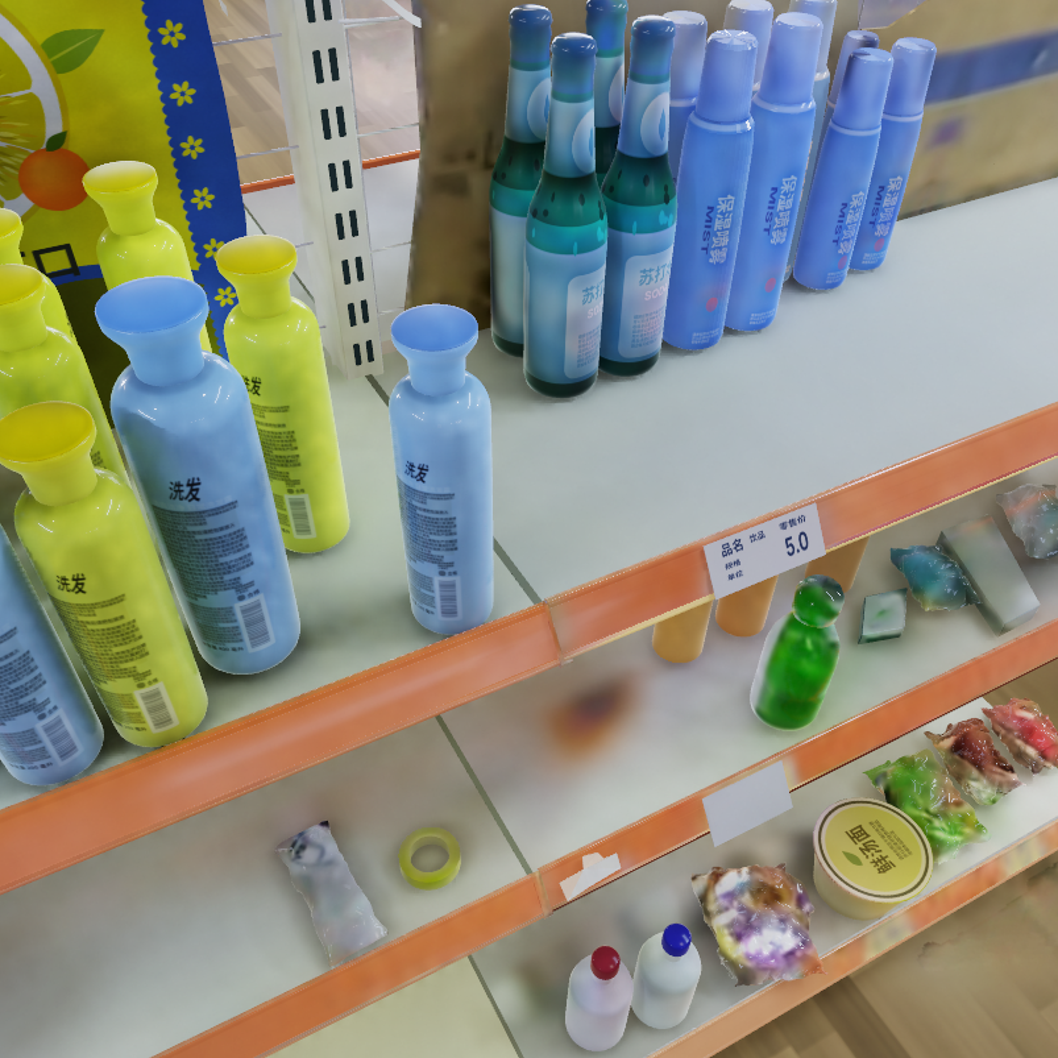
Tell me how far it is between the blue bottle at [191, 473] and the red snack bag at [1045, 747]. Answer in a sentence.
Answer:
The distance from the blue bottle at [191, 473] to the red snack bag at [1045, 747] is 1375mm.
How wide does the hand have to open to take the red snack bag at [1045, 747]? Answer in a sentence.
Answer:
The red snack bag at [1045, 747] measures 74mm across.
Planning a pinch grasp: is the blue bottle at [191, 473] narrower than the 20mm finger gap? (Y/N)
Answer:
N.
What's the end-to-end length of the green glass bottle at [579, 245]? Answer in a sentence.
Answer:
At full length, the green glass bottle at [579, 245] measures close to 237mm.
